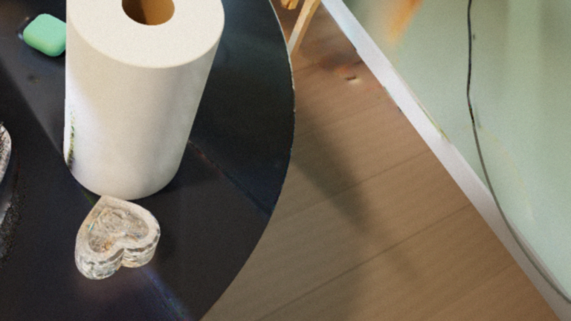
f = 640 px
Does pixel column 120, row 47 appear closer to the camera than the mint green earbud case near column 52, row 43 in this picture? yes
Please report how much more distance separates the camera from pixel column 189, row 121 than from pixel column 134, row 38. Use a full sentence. Subtracting the depth of pixel column 134, row 38 from that of pixel column 189, row 121 gives 0.107 metres.
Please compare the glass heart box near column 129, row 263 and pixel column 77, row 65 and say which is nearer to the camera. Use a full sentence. The glass heart box near column 129, row 263 and pixel column 77, row 65 differ in depth, and the closer of them is pixel column 77, row 65.
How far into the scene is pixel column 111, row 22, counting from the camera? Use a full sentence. In this image, the depth of pixel column 111, row 22 is roughly 0.495 metres.
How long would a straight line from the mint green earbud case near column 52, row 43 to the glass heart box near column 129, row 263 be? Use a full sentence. The estimated distance from the glass heart box near column 129, row 263 to the mint green earbud case near column 52, row 43 is 0.276 metres.
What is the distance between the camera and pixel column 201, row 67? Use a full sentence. The distance from the camera to pixel column 201, row 67 comes out to 0.520 metres.
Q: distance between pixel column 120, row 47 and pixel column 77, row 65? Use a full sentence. Measured in 3D, the distance from pixel column 120, row 47 to pixel column 77, row 65 is 0.053 metres.
